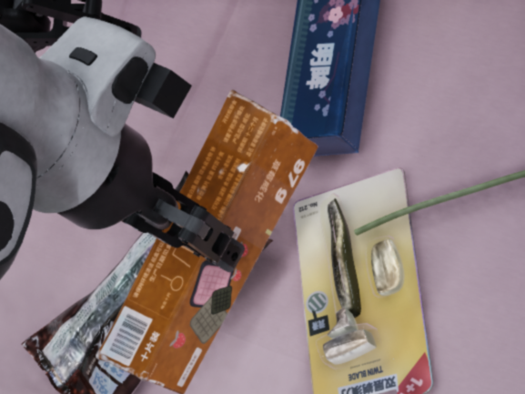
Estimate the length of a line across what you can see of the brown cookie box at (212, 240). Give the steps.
Real size ≈ 20.8 cm
Endpoints: (141, 380), (276, 114)
Size in the image = √((276 − 141)² + (380 − 114)²) = 298 px
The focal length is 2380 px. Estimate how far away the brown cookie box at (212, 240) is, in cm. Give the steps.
Distance = focal length × real size / size in the image = 2380 × 20.8 / 298 = 166.1 cm
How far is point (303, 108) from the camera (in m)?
1.801
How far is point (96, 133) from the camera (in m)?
1.522
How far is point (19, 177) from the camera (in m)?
1.452
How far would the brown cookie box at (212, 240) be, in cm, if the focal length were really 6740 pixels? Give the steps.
Distance = focal length × real size / size in the image = 6740 × 20.8 / 298 = 470.4 cm
